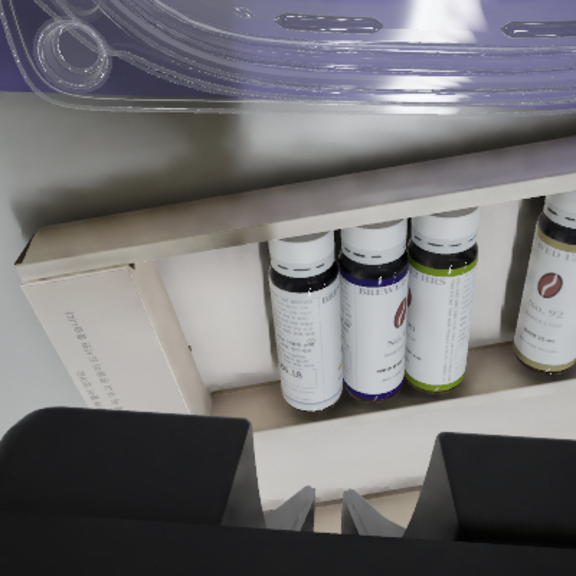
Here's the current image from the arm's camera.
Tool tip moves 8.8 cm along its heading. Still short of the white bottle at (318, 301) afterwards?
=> No.
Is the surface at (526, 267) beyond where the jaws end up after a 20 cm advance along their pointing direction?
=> No.
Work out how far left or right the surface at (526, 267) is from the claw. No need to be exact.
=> Right: 7 cm.
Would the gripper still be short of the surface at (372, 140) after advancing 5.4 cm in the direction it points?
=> Yes.
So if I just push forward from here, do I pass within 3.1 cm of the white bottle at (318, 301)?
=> Yes.
